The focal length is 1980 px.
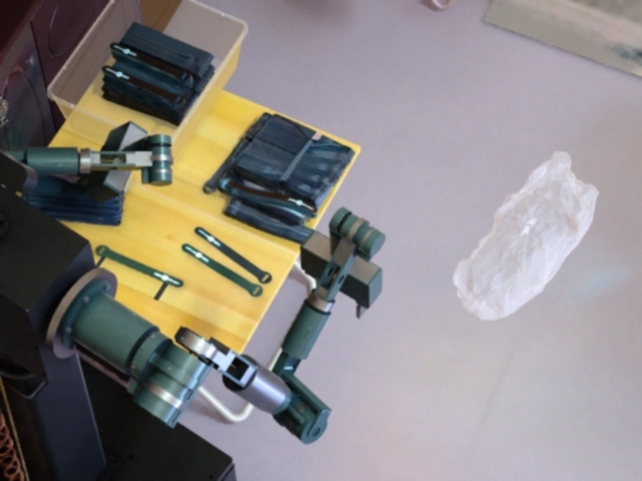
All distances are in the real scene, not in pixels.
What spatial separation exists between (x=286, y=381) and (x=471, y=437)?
3.267 feet

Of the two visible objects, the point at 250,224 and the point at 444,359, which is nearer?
the point at 250,224

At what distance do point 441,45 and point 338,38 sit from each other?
261mm

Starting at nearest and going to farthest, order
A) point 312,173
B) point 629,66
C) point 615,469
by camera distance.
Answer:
point 312,173 < point 615,469 < point 629,66

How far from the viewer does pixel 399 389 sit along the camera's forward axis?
14.755ft

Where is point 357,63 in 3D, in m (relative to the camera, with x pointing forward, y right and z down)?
(4.956, 0.092, -0.443)

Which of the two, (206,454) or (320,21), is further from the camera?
(320,21)

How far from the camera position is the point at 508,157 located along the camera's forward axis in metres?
4.809

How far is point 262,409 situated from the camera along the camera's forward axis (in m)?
3.427

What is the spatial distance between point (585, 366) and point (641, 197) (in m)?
0.479

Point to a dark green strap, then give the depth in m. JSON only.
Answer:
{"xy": [195, 254], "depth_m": 4.090}

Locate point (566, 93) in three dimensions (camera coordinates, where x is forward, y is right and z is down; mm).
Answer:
(4901, 606, -363)

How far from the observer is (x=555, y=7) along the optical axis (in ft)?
16.500

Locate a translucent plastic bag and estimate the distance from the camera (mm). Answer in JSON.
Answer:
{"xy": [495, 281], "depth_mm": 4549}

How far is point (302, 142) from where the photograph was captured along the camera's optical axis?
4152mm

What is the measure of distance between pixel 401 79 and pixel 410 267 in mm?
537

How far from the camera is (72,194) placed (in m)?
4.065

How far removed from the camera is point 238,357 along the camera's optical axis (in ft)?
10.807

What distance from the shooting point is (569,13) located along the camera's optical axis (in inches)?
197.59
